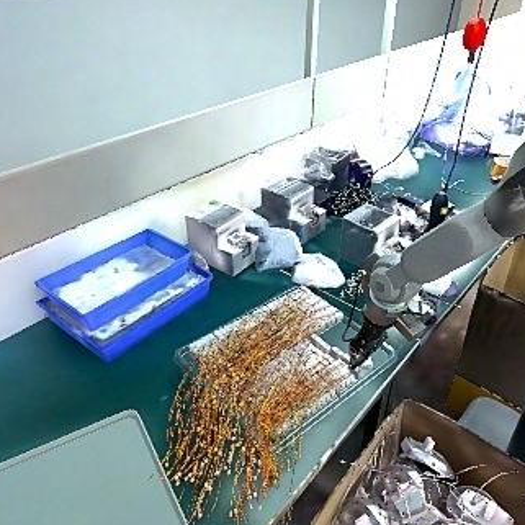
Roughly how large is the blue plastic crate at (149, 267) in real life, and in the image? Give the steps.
Actual span ~ 37.7 cm
Opposite edges: (62, 328), (183, 245)
Apparent span = sqrt((183 - 62)**2 + (328 - 245)**2) = 147 px
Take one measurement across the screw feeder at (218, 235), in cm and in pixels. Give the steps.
Actual span ~ 23.1 cm
Opposite edges: (202, 205), (239, 271)
Apparent span = sqrt((239 - 202)**2 + (271 - 205)**2) = 76 px
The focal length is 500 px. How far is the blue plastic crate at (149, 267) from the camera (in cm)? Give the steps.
Depth = focal length * actual span / apparent span = 500 * 37.7 / 147 = 128.2 cm
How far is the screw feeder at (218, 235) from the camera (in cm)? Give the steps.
Depth = focal length * actual span / apparent span = 500 * 23.1 / 76 = 152.0 cm
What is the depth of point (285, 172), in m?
1.882
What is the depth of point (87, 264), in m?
1.350
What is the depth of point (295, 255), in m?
1.502
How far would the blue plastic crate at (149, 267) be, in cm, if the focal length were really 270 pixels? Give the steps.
Depth = focal length * actual span / apparent span = 270 * 37.7 / 147 = 69.2 cm
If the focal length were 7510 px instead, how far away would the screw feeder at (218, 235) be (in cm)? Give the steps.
Depth = focal length * actual span / apparent span = 7510 * 23.1 / 76 = 2282.6 cm
